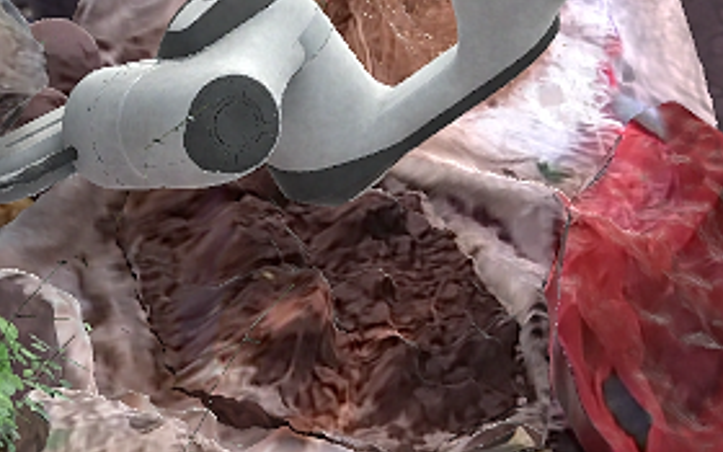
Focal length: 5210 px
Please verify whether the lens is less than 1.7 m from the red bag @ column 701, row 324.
No
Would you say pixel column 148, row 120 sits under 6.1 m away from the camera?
Yes
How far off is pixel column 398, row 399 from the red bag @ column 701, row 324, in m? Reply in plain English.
Around 0.24 m, point to point.
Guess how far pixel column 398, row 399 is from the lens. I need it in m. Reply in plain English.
That's 3.69 m.
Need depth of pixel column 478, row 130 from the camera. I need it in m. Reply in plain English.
Depth: 3.89 m.
